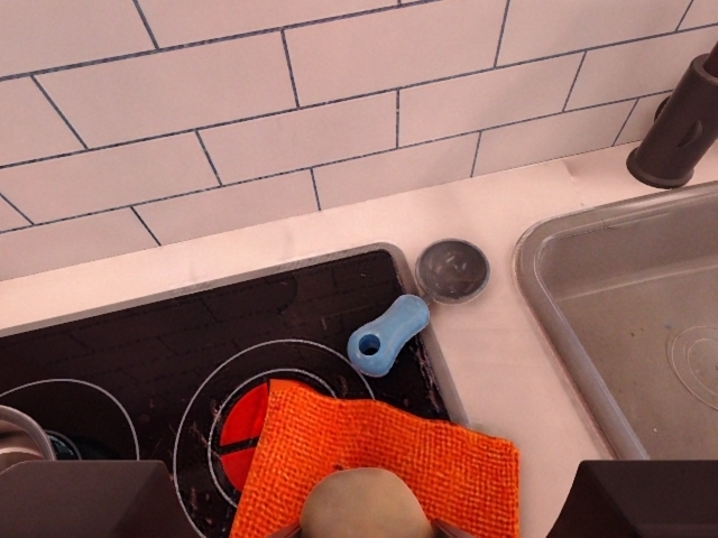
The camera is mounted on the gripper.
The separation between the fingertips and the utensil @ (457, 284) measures 12.3 cm.
